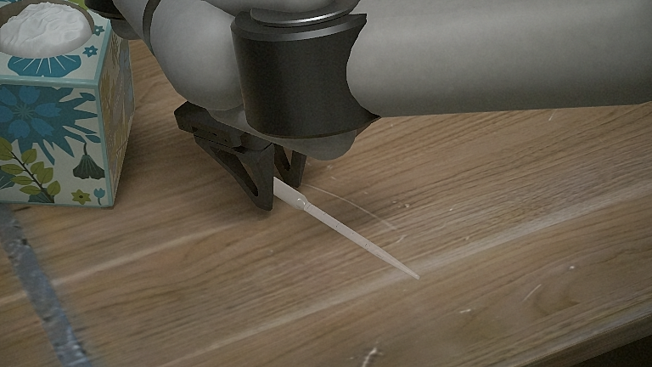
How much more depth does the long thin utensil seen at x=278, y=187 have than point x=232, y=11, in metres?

0.40 metres

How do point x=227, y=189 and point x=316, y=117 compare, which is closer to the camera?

Point x=316, y=117

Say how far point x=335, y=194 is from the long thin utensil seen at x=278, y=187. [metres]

0.05 metres

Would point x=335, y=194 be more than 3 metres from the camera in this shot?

No

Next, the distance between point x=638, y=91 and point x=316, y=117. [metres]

0.18 metres

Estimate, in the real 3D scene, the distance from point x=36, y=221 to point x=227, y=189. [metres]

0.15 metres

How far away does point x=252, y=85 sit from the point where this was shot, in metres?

1.17 metres

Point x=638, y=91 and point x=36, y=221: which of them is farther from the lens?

Point x=36, y=221

